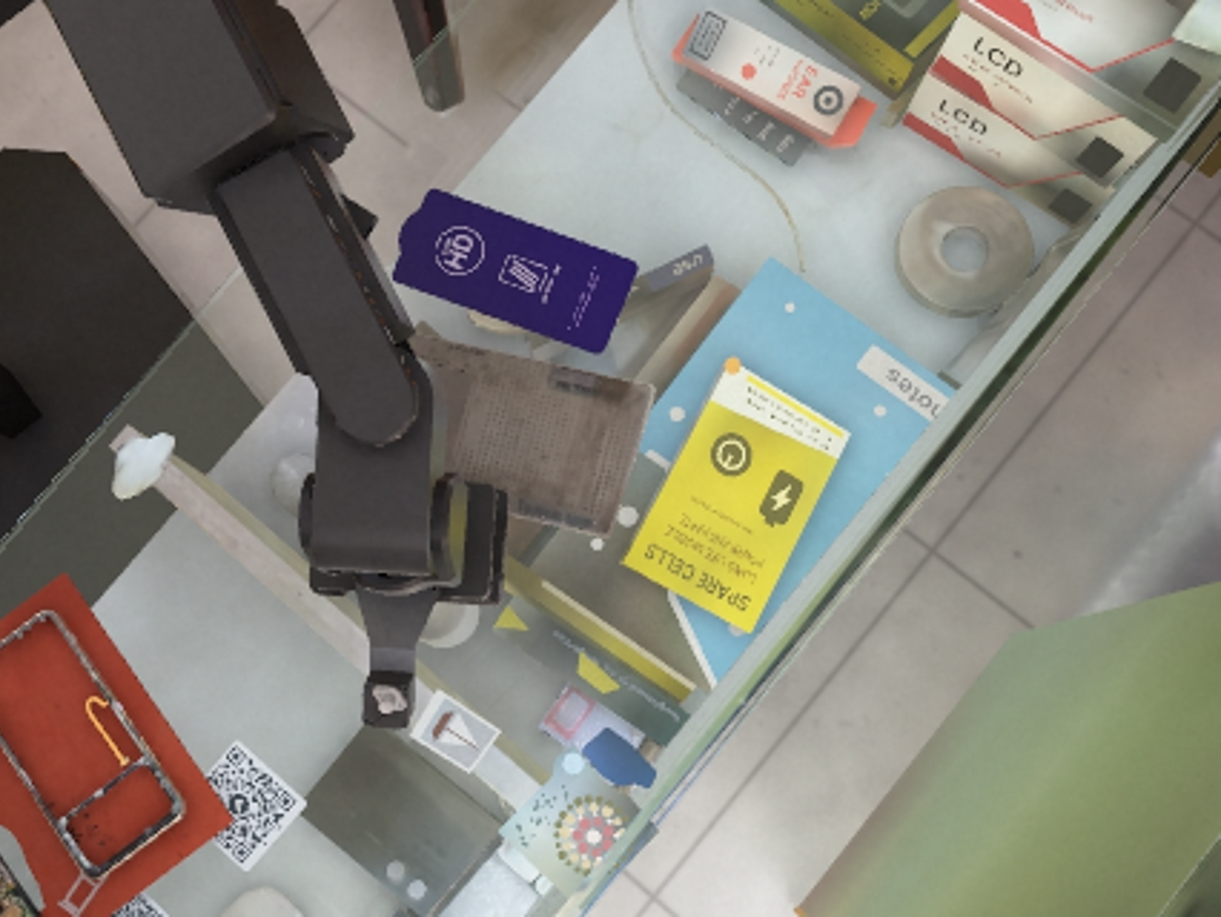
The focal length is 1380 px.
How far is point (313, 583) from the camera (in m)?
0.776
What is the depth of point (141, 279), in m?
1.805
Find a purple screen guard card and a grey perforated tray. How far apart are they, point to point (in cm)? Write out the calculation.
Purple screen guard card: at (437, 239), depth ≈ 95.4 cm
Grey perforated tray: at (525, 419), depth ≈ 91.8 cm
Difference across the image ≈ 14.0 cm
Depth difference = 95.4 − 91.8 = 3.6 cm
Distance = √(difference across the image² + depth difference²) = √(14.0² + 3.6²) = 14.5 cm
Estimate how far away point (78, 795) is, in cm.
90.2
